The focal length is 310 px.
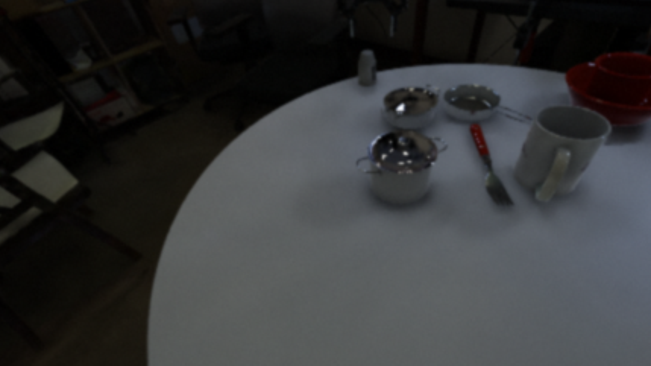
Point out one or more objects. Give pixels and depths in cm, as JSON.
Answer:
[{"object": "chair", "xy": [50, 183], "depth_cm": 122.9}, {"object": "white mug", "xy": [559, 131], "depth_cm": 44.4}, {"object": "shaker bottle", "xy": [369, 64], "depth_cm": 69.3}, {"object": "silver lid", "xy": [384, 151], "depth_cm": 42.8}, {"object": "utensil", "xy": [495, 187], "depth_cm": 45.5}, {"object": "silver pot", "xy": [411, 190], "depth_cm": 43.4}]

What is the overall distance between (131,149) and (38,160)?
72.1cm

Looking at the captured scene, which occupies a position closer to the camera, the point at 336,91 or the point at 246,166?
the point at 246,166

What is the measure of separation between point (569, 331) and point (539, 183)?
0.20 meters

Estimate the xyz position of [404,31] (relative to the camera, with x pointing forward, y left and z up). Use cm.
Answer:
(229.0, -58.1, 112.1)

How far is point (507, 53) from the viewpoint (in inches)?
73.31

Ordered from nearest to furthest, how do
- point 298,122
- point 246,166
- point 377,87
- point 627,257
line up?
point 627,257 < point 246,166 < point 298,122 < point 377,87

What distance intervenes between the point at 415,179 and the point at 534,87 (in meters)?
0.42

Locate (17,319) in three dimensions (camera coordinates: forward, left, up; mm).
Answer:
(1039, 1071, -475)

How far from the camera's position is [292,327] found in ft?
1.13

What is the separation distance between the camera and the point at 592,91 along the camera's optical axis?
52.2 centimetres

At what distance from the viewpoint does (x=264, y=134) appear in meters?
0.64

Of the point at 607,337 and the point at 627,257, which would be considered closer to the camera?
the point at 607,337

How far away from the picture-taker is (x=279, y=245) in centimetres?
42.9

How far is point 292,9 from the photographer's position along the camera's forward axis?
1540mm

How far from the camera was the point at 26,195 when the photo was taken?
37.56 inches

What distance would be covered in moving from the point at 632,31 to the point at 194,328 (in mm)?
1684

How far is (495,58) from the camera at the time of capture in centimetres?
192.6
